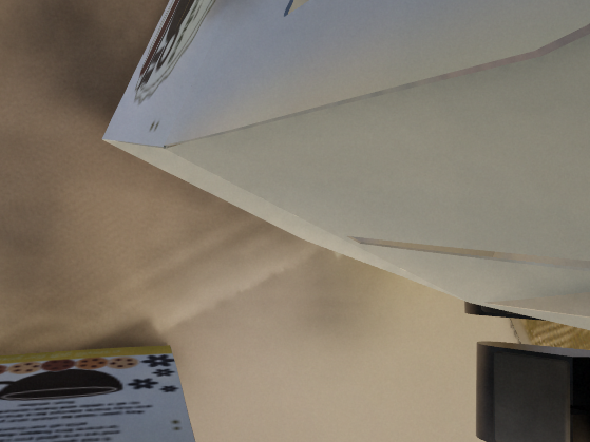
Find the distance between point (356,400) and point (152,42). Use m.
0.217
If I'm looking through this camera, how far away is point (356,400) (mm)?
304
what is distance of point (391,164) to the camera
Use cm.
7.2
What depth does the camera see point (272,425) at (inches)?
11.4
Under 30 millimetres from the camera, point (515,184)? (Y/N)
N.
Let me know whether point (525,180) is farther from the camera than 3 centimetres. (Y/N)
Y.
